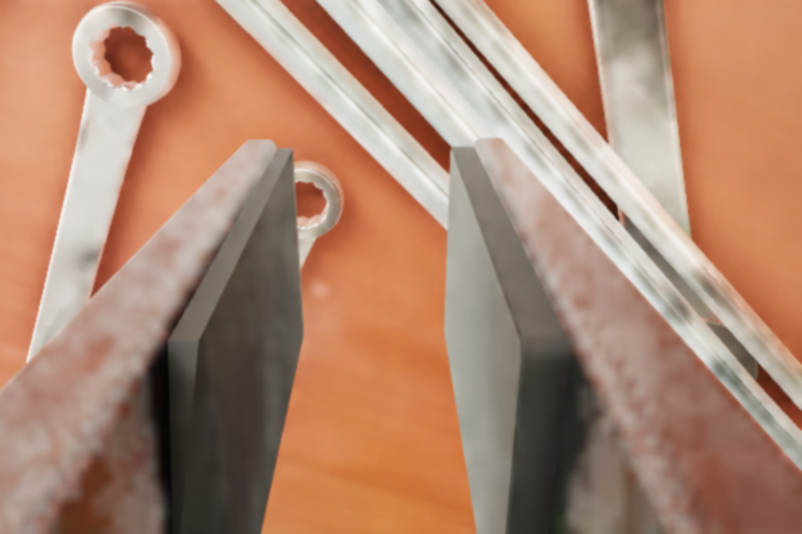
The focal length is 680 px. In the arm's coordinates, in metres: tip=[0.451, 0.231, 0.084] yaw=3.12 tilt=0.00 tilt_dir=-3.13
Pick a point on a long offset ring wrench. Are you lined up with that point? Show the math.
Long offset ring wrench: pixel (368, 132)
Spot straight below the gripper: (377, 165)
Error right in the picture ≈ -0.001 m
Error up in the picture ≈ 0.011 m
Picture right, in the arm's axes = (cos(yaw), sin(yaw)) = (cos(3.12), sin(3.12)) = (-1.000, 0.022)
Picture up, in the arm's axes = (-sin(yaw), cos(yaw)) = (-0.022, -1.000)
Move = error right × picture right + error up × picture up = -0.001 × (-1.000, 0.022) + 0.011 × (-0.022, -1.000) = (0.001, -0.011) m
Target = tip + move = (0.451, 0.231) + (0.001, -0.011) = (0.452, 0.220) m
Distance to move = √(0.001² + (-0.011)²) = 0.011 m
Lined up (within 0.02 m)? 0.011 < 0.02, so yes
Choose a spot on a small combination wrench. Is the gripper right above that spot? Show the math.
Small combination wrench: pixel (319, 176)
Spot straight below the gripper: (377, 165)
Error right in the picture ≈ -0.011 m
Error up in the picture ≈ 0.000 m
Picture right, in the arm's axes = (cos(yaw), sin(yaw)) = (cos(3.12), sin(3.12)) = (-1.000, 0.022)
Picture up, in the arm's axes = (-sin(yaw), cos(yaw)) = (-0.022, -1.000)
Move = error right × picture right + error up × picture up = -0.011 × (-1.000, 0.022) + 0.000 × (-0.022, -1.000) = (0.011, 0.000) m
Target = tip + move = (0.451, 0.231) + (0.011, 0.000) = (0.462, 0.231) m
Distance to move = √(0.011² + 0.000²) = 0.011 m
Lined up (within 0.02 m)? 0.011 < 0.02, so yes
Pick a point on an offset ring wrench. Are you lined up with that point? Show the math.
Offset ring wrench: pixel (629, 189)
Spot straight below the gripper: (377, 165)
Error right in the picture ≈ 0.043 m
Error up in the picture ≈ 0.000 m
Picture right, in the arm's axes = (cos(yaw), sin(yaw)) = (cos(3.12), sin(3.12)) = (-1.000, 0.022)
Picture up, in the arm's axes = (-sin(yaw), cos(yaw)) = (-0.022, -1.000)
Move = error right × picture right + error up × picture up = 0.043 × (-1.000, 0.022) + 0.000 × (-0.022, -1.000) = (-0.043, 0.001) m
Target = tip + move = (0.451, 0.231) + (-0.043, 0.001) = (0.408, 0.232) m
Distance to move = √((-0.043)² + 0.001²) = 0.043 m
Lined up (within 0.02 m)? 0.043 ≥ 0.02, so no
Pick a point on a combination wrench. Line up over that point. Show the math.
Combination wrench: pixel (66, 289)
Spot straight below the gripper: (377, 165)
Error right in the picture ≈ -0.063 m
Error up in the picture ≈ -0.024 m
Picture right, in the arm's axes = (cos(yaw), sin(yaw)) = (cos(3.12), sin(3.12)) = (-1.000, 0.022)
Picture up, in the arm's axes = (-sin(yaw), cos(yaw)) = (-0.022, -1.000)
Move = error right × picture right + error up × picture up = -0.063 × (-1.000, 0.022) + (-0.024) × (-0.022, -1.000) = (0.064, 0.023) m
Target = tip + move = (0.451, 0.231) + (0.064, 0.023) = (0.515, 0.254) m
Distance to move = √(0.064² + 0.023²) = 0.068 m
Already lined up (within 0.02 m)? 0.068 ≥ 0.02, so no
